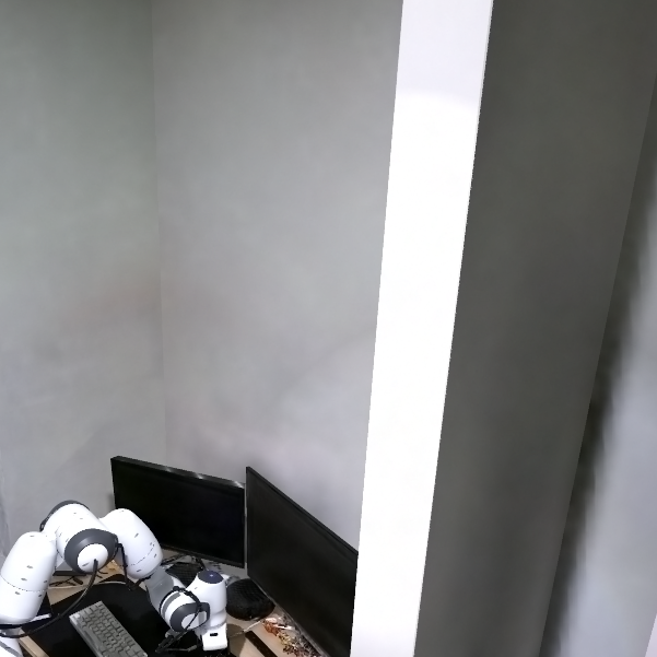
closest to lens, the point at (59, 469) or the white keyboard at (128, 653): The white keyboard at (128, 653)
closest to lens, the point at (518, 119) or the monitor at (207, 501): The point at (518, 119)
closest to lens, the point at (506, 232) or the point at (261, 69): The point at (506, 232)
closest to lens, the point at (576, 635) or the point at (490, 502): The point at (490, 502)
